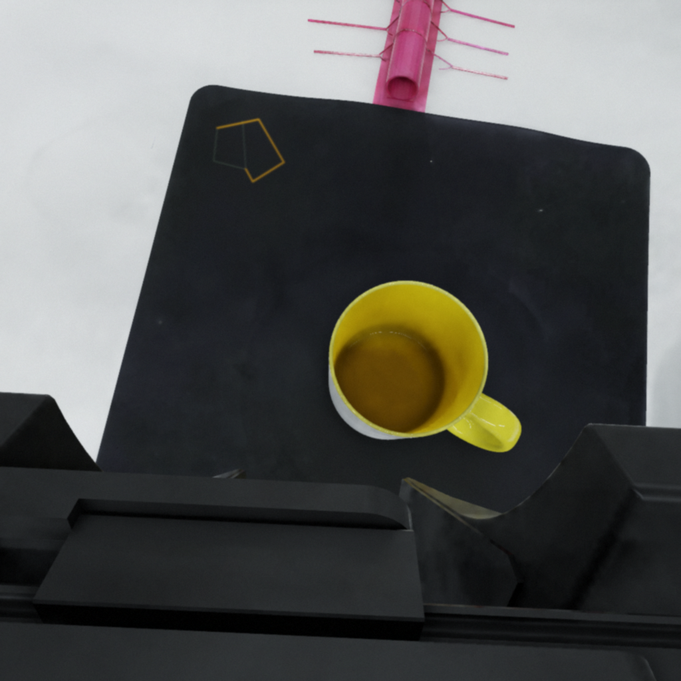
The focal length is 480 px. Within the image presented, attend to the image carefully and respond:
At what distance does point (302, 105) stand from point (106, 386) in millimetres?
263

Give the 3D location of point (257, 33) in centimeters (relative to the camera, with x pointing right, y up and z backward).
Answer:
(-7.0, 25.7, -40.0)

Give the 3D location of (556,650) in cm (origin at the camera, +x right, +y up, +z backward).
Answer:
(1.5, -2.1, -3.3)

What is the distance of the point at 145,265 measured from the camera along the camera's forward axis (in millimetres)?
354

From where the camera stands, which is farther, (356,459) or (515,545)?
(356,459)

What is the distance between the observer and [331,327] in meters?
0.345

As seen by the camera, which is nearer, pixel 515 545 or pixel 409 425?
pixel 515 545

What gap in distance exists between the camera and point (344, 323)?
0.260m

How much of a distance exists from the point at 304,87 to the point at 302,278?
166mm

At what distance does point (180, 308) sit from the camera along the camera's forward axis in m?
0.345

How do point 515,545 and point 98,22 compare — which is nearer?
point 515,545

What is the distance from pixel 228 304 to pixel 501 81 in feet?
0.952

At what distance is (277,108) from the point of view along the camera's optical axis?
38.2 centimetres

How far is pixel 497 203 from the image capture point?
14.53 inches

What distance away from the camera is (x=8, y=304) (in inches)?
13.57

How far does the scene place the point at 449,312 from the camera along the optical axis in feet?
0.871

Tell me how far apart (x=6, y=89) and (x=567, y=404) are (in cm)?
49.7
